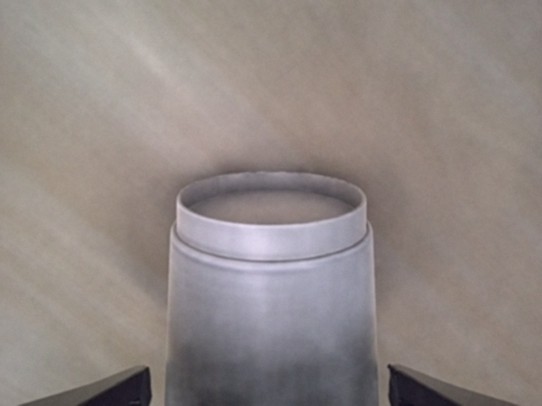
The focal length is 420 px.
For this image, determine the depth of the spot at x=411, y=256.
Options: 158.4 centimeters | 18.0 centimeters | 37.1 centimeters | 76.7 centimeters
Answer: 18.0 centimeters
Quick one: the spot at x=468, y=15 or the spot at x=380, y=371, which is farther out from the camera?
Options: the spot at x=468, y=15 | the spot at x=380, y=371
Answer: the spot at x=380, y=371
What's the distance from my viewpoint to the spot at x=197, y=29?
Options: 2.4 centimeters | 4.3 centimeters | 14.0 centimeters | 7.8 centimeters
Answer: 14.0 centimeters
Are the camera and the spot at x=266, y=40 separated by more than 8 centimeters?
Options: Yes | No
Answer: Yes
At what distance from the camera does the spot at x=356, y=63 appear?
Options: 14.6 centimeters | 47.4 centimeters | 26.3 centimeters | 85.6 centimeters
Answer: 14.6 centimeters
How far back from the lens is the spot at x=146, y=48?
Options: 21.0 centimeters | 14.3 centimeters
Answer: 14.3 centimeters
Estimate the distance that separates the spot at x=411, y=256 and the spot at x=356, y=63.
Options: 8.4 centimeters | 3.9 centimeters
Answer: 8.4 centimeters
